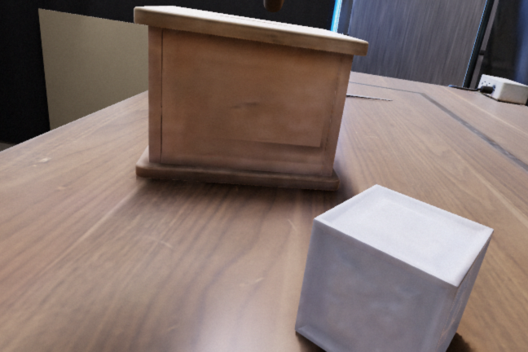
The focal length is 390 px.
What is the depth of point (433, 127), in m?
0.570
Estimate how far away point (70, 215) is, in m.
0.219
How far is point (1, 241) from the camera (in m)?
0.189
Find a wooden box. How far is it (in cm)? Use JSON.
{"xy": [292, 106], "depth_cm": 28.0}
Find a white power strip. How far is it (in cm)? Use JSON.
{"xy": [511, 91], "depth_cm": 93.1}
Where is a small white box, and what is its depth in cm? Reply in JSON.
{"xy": [415, 275], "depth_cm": 12.7}
